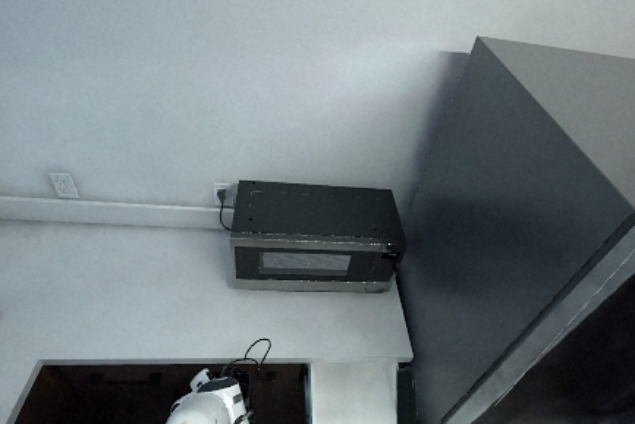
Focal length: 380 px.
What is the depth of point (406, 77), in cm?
127.7
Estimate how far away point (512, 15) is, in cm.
116.9
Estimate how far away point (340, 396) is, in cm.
137.1
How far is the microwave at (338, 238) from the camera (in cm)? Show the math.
Physical size ≈ 59.8 cm
Edges: (230, 234), (405, 241)
Size in the image = √((405 − 230)² + (241 − 234)²) = 175 px
Depth = focal length × physical size ÷ size in the image = 380 × 59.8 ÷ 175 = 129.9 cm
